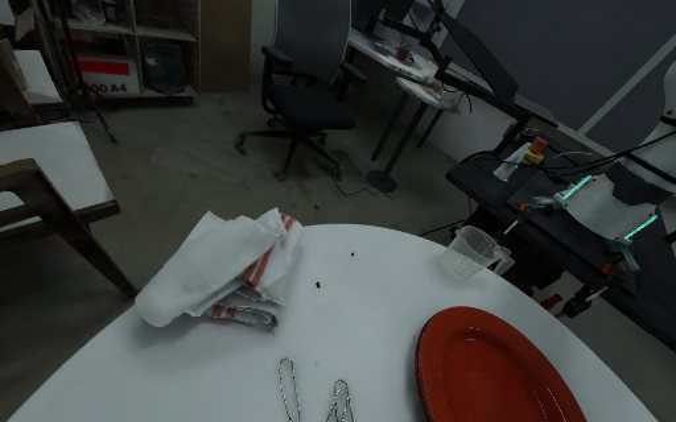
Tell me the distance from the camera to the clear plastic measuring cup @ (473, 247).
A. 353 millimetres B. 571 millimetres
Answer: B
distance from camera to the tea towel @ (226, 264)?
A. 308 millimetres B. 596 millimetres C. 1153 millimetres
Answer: A
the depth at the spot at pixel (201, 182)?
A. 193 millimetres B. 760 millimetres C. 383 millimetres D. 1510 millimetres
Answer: D
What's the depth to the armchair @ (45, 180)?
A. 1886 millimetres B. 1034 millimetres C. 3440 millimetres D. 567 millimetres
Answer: D
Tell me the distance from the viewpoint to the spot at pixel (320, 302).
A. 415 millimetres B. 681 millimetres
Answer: A
